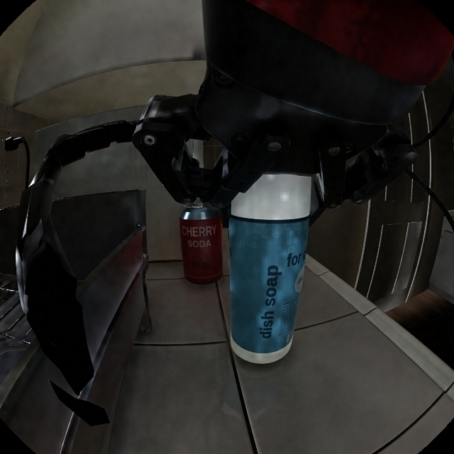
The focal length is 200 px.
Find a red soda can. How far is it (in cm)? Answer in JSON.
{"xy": [196, 219], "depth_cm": 28.0}
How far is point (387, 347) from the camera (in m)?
0.144
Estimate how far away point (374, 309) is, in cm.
20.6
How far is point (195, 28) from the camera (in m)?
0.219
